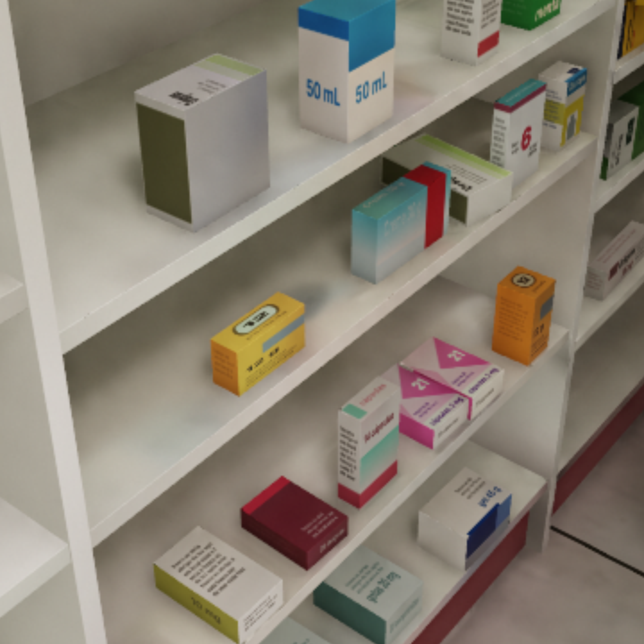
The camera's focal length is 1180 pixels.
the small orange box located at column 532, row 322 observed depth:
114cm
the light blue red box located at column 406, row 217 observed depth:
89cm
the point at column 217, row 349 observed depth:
78cm
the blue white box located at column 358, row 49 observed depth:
74cm
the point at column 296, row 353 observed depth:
82cm
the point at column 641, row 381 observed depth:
149cm
